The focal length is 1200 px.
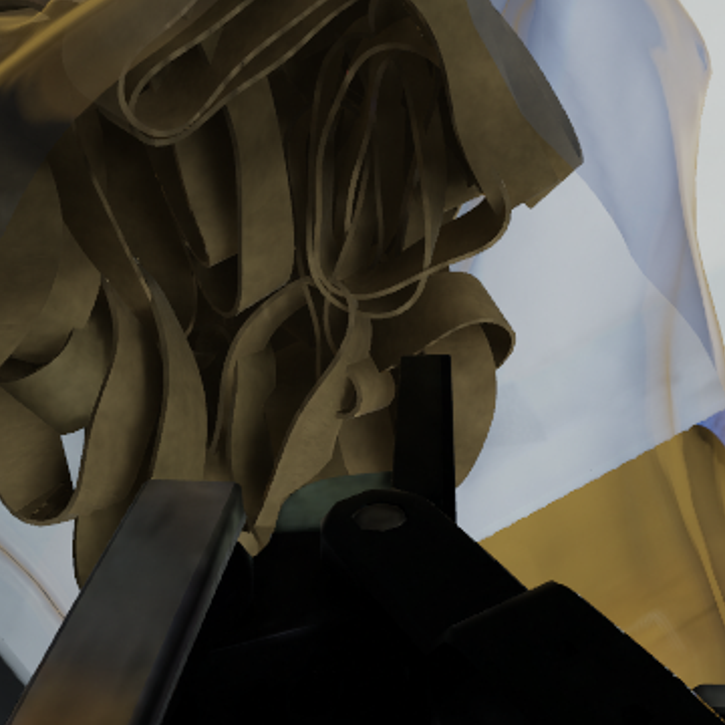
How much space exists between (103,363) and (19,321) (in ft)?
0.061

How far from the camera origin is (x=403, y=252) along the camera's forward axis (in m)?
0.218

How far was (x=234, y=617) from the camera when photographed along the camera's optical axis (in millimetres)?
114

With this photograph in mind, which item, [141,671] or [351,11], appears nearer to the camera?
[141,671]

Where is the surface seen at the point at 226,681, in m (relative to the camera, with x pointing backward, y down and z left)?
(-0.116, 0.029, 0.012)

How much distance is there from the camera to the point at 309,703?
0.398 ft

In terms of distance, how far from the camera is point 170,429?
20.1cm

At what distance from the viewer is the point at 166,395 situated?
0.201 metres

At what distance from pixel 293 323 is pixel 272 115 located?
52mm

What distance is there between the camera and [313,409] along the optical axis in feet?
0.689

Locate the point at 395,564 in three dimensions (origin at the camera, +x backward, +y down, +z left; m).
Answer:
(-0.113, 0.018, -0.003)

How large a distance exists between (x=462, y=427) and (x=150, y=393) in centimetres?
5.4

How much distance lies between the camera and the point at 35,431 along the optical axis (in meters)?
0.198

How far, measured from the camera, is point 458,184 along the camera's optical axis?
0.215 m

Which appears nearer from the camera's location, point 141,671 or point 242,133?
point 141,671

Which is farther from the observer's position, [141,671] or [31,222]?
[31,222]
